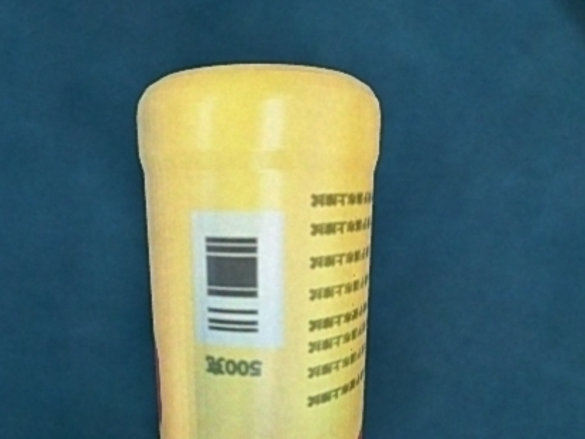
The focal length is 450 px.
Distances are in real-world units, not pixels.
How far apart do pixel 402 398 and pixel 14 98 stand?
0.542ft

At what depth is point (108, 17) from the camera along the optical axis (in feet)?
0.464

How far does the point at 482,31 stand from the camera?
0.158 metres

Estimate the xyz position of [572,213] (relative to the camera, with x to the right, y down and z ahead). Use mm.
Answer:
(98, 0, 167)

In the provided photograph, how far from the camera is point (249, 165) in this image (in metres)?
0.091

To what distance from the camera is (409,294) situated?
0.530ft

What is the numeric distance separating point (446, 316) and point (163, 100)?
123 mm

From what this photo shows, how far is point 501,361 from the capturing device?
16.9 cm

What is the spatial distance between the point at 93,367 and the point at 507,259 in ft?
0.496

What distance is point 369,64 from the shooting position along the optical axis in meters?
0.153

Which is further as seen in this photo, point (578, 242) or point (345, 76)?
point (578, 242)

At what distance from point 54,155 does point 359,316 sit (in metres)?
0.106

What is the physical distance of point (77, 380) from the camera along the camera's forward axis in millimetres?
147

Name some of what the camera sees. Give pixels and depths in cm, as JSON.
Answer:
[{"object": "yellow bottle", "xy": [237, 134], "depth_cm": 9.0}]

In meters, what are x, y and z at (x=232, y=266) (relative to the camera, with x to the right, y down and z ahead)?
(-0.013, 0.010, 0.093)

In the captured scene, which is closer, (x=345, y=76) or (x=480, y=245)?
(x=345, y=76)

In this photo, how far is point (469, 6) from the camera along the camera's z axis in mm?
156

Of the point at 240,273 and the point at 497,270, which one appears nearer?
the point at 240,273
